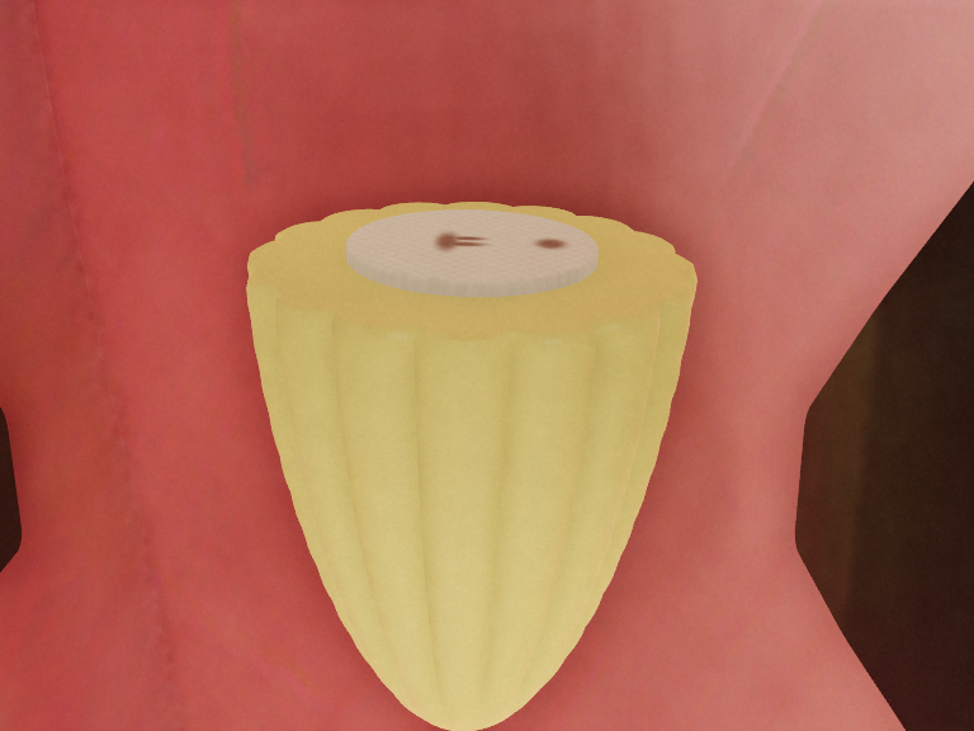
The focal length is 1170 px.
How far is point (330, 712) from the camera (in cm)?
11.2
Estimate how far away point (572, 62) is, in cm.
10.0
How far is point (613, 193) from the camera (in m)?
0.10
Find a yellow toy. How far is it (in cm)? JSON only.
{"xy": [393, 364], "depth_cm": 7.3}
